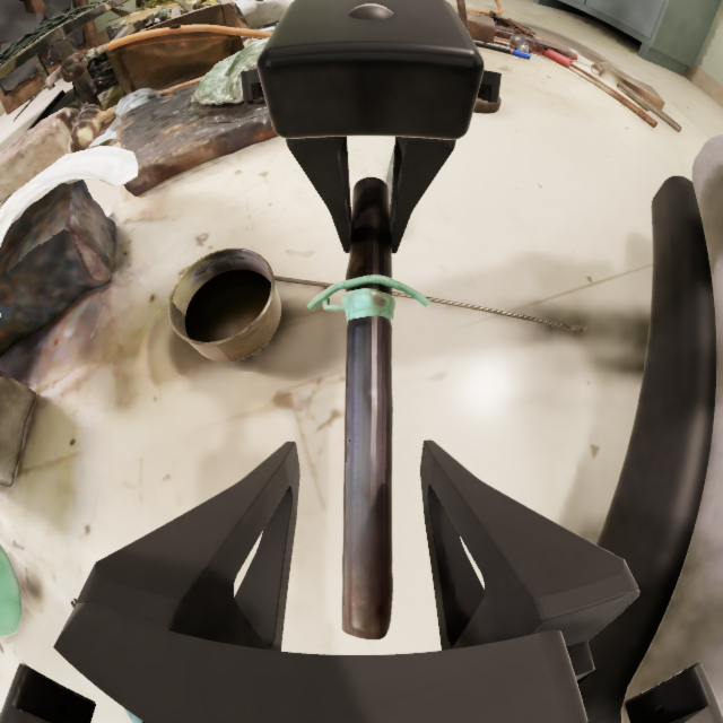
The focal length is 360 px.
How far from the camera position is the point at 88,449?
0.23 metres

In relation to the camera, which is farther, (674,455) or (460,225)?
(460,225)

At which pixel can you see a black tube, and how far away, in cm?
[372,251], 17.1 cm

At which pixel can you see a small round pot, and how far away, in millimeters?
(235, 321), 259 millimeters

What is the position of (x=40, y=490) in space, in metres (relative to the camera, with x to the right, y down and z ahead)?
(-0.293, 0.118, 0.215)

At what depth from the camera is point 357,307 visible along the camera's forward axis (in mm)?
160

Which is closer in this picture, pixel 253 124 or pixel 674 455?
pixel 674 455

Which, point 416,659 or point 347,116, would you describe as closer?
point 416,659

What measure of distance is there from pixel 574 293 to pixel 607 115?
522 millimetres

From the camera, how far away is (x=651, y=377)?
18.5 cm

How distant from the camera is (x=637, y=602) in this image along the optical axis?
0.342 feet

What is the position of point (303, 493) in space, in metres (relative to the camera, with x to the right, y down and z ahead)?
(-0.039, 0.087, 0.224)

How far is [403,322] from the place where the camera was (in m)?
0.27

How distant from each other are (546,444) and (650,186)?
1.499ft

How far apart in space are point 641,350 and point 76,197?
0.56 m

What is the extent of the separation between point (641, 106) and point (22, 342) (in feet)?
4.04

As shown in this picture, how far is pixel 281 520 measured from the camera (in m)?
0.10

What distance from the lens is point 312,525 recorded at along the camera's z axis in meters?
0.21

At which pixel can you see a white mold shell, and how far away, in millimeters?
(115, 168), 245 millimeters

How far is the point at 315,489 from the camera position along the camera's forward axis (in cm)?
22.5
